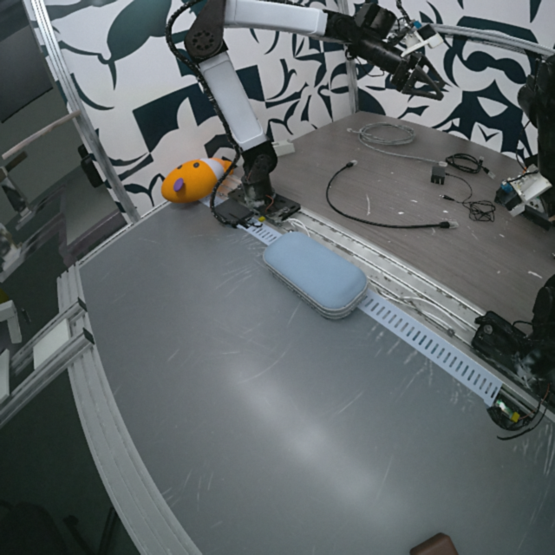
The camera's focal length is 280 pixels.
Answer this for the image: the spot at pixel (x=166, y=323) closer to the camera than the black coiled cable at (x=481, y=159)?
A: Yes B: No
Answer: A: Yes
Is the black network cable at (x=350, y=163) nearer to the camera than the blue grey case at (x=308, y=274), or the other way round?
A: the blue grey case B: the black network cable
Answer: A: the blue grey case
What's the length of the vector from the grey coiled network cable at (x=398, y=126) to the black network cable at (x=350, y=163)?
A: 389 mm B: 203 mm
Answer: A: 389 mm
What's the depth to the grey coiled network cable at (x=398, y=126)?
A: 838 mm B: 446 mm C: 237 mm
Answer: A: 838 mm
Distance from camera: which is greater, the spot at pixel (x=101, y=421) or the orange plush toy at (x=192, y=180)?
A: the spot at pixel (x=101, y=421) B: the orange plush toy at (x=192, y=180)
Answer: B: the orange plush toy at (x=192, y=180)
